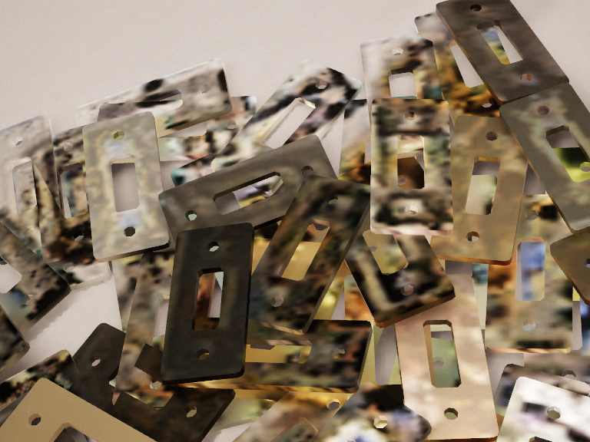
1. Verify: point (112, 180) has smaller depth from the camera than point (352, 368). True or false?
false
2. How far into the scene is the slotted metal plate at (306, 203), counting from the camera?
Looks like 352 millimeters.
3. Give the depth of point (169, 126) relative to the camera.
Maybe 384 millimeters.
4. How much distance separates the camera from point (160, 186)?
Roughly 369 millimeters from the viewpoint.
